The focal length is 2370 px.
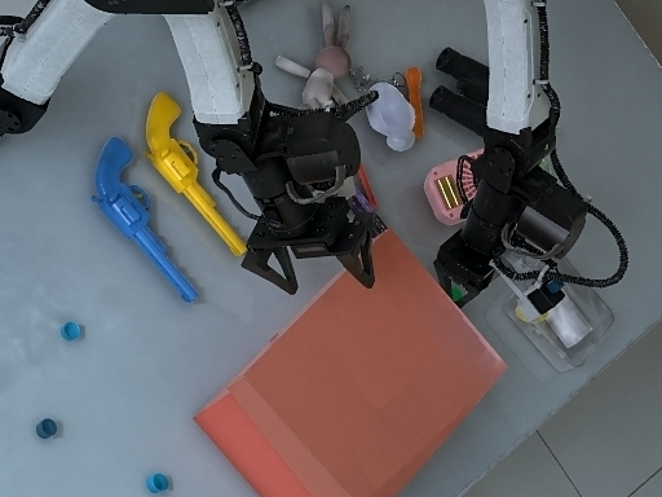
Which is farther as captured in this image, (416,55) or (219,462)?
(416,55)

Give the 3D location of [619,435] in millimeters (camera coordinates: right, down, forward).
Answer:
(430, 278, 3534)

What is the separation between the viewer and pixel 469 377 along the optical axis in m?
2.674

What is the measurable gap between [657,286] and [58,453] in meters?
0.959

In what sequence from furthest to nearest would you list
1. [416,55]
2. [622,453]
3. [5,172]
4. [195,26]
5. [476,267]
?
1. [622,453]
2. [416,55]
3. [476,267]
4. [5,172]
5. [195,26]

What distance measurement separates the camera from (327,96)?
9.353 ft

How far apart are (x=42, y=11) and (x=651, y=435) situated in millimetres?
1541

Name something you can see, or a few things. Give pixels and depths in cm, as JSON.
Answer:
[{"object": "black binoculars", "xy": [468, 80], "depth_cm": 299.6}, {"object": "rabbit doll", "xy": [331, 65], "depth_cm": 287.2}, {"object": "red cardboard box", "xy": [349, 372], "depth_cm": 257.7}, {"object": "clear plastic container", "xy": [539, 342], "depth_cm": 290.9}, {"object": "yellow toy gun", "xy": [186, 183], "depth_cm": 268.2}, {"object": "blue toy gun", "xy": [122, 201], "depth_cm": 261.0}]

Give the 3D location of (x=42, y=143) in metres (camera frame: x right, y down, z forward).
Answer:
(-0.319, -0.116, 2.617)

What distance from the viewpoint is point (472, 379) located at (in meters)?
2.675

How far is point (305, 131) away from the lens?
7.951 ft

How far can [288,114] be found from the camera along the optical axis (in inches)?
96.47

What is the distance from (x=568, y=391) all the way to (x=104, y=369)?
0.658 meters

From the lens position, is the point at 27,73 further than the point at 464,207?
No

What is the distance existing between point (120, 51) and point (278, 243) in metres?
0.363

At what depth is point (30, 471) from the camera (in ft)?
7.994

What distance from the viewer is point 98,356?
2.544 meters

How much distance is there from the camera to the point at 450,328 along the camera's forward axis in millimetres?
2688
